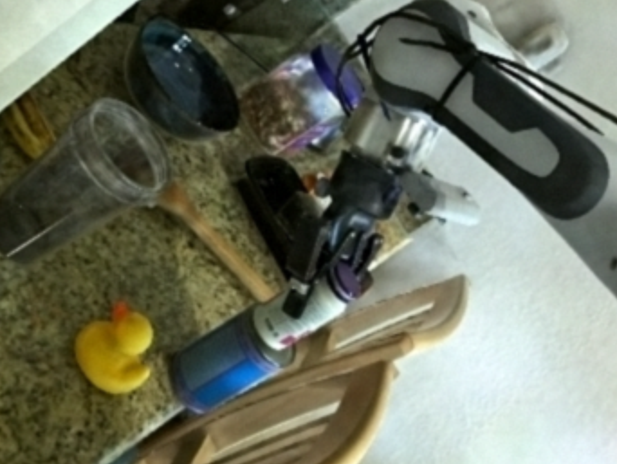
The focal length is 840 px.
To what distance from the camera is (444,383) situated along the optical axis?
178.6 centimetres

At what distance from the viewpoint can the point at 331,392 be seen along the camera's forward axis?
1220 mm

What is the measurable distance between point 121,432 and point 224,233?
38.2cm

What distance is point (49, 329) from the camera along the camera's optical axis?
817mm

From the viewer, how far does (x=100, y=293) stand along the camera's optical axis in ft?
2.941

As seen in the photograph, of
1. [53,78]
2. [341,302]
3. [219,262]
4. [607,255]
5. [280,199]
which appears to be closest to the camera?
[607,255]

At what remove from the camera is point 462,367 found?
176.4cm

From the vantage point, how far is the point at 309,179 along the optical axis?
56.28 inches

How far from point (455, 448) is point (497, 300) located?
0.338m

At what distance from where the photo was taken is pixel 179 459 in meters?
1.290

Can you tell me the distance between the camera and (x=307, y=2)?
172.5 cm

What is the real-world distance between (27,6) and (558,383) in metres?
1.360

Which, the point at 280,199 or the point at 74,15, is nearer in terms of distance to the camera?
the point at 74,15

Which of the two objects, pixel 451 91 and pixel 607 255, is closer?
pixel 607 255

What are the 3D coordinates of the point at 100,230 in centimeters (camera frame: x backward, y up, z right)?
(-94.8, 0.3, -22.4)

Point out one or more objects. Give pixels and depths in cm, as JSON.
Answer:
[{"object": "clear cup", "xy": [31, 226], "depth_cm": 78.8}, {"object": "clear jar", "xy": [267, 112], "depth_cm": 135.4}, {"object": "blue can", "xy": [228, 371], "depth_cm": 88.0}, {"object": "dark bowl", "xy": [174, 69], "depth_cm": 124.0}, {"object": "yellow rubber duck", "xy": [123, 369], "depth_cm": 82.7}]

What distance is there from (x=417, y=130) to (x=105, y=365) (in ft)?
1.193

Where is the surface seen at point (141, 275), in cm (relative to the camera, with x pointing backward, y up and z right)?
(-96.5, -4.7, -18.3)
